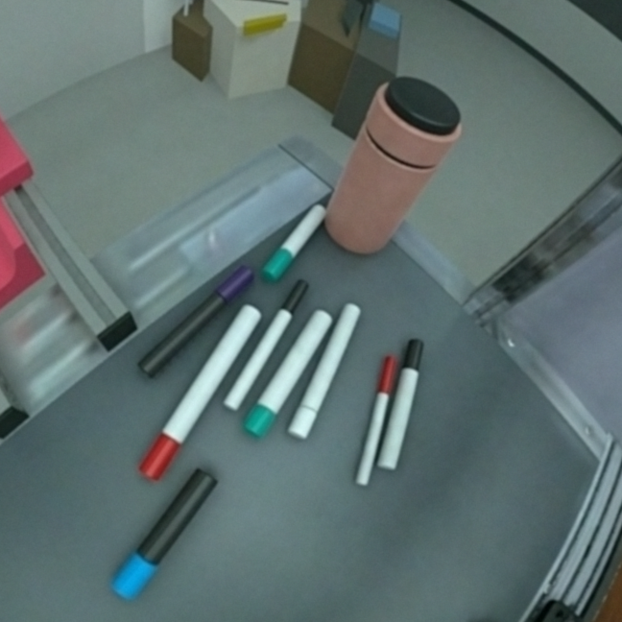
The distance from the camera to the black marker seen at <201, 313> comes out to 28 cm.
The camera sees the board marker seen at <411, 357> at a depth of 31 cm.
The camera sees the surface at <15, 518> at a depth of 20 cm.
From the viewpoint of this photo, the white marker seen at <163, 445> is 23 cm away.
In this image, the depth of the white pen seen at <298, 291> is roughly 31 cm.
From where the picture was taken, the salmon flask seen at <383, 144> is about 25 cm away.
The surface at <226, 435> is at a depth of 26 cm.
